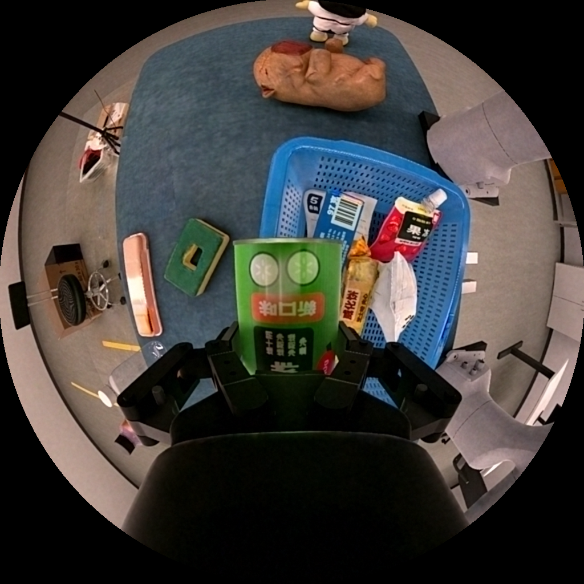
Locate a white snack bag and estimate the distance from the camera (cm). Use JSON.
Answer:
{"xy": [391, 314], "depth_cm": 20.3}

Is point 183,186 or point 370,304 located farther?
point 183,186

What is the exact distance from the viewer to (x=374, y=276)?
226 millimetres

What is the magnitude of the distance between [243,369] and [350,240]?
19.8 centimetres

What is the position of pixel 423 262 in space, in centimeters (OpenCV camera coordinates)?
(23.4, -5.2, 30.5)

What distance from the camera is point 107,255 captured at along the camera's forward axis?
102.4 cm

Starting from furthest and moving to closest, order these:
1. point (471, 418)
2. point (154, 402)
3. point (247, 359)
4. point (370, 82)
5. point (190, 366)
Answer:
point (471, 418) > point (370, 82) > point (247, 359) > point (190, 366) > point (154, 402)

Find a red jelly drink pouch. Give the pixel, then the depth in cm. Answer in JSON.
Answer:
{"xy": [399, 235], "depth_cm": 23.8}

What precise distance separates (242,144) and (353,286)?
0.933ft

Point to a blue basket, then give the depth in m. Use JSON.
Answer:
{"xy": [301, 170], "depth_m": 0.217}

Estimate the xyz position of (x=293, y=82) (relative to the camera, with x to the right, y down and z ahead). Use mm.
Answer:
(2, -292, 172)

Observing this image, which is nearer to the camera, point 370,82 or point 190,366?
point 190,366

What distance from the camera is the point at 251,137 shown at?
10.26 inches

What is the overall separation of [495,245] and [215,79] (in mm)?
1936

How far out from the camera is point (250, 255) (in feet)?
0.323

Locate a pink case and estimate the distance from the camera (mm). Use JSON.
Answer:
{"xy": [141, 272], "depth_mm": 288}

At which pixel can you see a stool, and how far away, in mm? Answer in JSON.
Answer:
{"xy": [65, 288], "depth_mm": 614}

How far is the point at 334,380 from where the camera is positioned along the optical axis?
0.065 meters

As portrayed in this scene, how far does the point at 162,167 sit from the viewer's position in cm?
26.7

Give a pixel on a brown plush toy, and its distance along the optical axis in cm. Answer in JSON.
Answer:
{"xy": [353, 89], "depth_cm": 16.1}

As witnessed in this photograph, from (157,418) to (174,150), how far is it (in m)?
0.403

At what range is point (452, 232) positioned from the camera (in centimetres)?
20.8

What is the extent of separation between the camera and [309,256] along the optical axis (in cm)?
9.5
